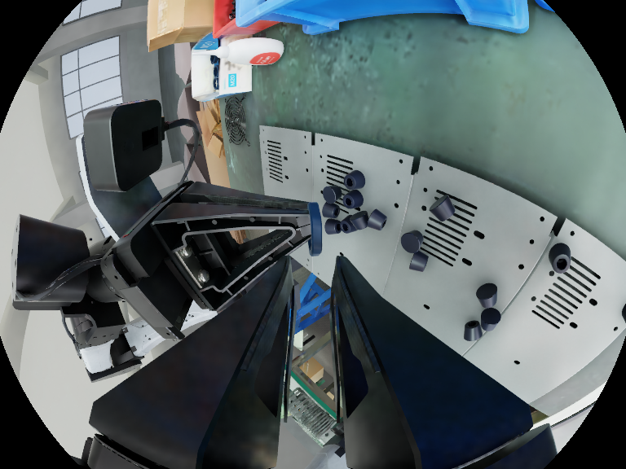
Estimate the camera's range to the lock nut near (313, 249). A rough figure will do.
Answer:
About 0.10 m.
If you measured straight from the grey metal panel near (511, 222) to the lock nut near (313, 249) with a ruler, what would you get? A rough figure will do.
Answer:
Somewhere around 0.13 m.
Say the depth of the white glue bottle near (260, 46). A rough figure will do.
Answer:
It's 0.18 m away.
